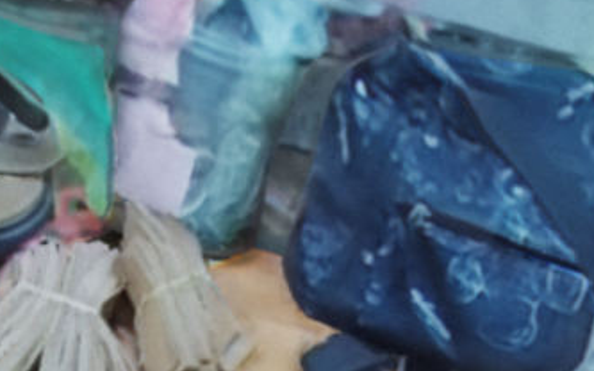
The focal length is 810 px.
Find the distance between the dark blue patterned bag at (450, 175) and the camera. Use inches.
Looking through the camera, the dark blue patterned bag at (450, 175) is about 22.4 in away.
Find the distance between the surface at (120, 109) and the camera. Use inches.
Looking through the camera, the surface at (120, 109) is about 25.5 in away.
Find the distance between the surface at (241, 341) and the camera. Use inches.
Looking through the camera, the surface at (241, 341) is about 23.5 in away.
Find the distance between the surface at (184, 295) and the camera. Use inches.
Looking through the camera, the surface at (184, 295) is about 23.3 in away.
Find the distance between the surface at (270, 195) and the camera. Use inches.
Looking through the camera, the surface at (270, 195) is about 31.7 in away.
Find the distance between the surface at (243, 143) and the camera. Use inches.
Looking through the camera, the surface at (243, 143) is about 25.2 in away.
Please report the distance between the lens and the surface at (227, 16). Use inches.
Seen from the camera, the surface at (227, 16) lies at a depth of 25.5 in.
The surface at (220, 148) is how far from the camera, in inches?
The surface at (220, 148) has a depth from the camera of 25.0 in.
